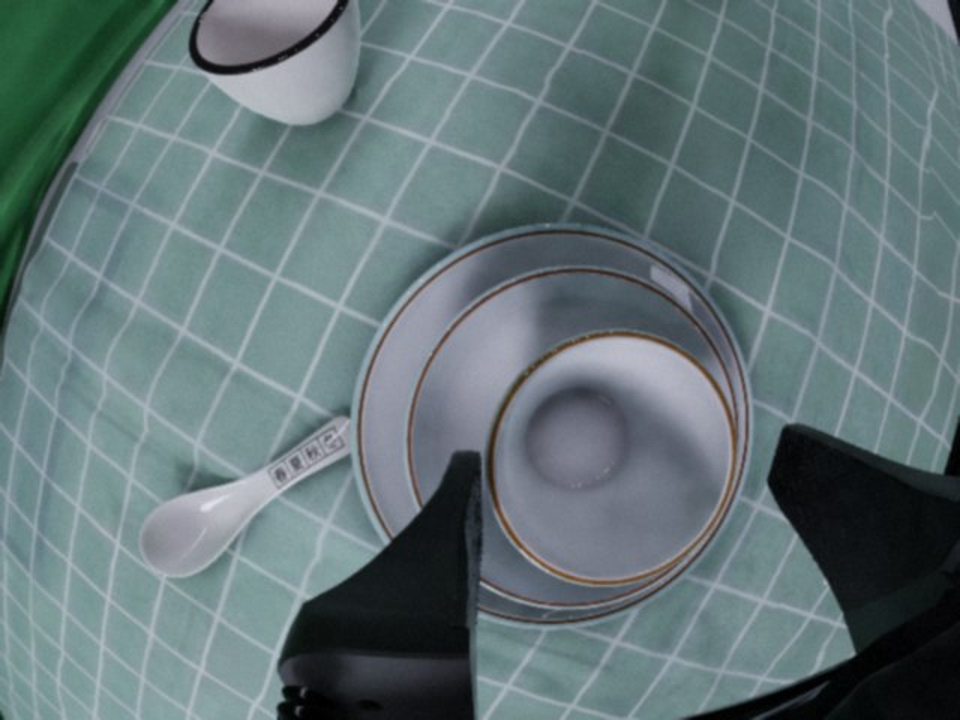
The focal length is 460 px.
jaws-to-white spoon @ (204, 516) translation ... 18.4 centimetres left, 7.7 centimetres down, 6.1 centimetres forward
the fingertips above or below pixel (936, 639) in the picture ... above
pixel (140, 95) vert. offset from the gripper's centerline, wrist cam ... 15.8 centimetres up
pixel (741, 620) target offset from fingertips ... 10.2 centimetres right, 13.8 centimetres down, 3.5 centimetres forward
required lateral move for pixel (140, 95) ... left
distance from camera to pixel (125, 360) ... 20.3 centimetres
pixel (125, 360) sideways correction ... 23.8 centimetres left
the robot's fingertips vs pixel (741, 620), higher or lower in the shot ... higher
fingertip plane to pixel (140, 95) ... 17.2 centimetres
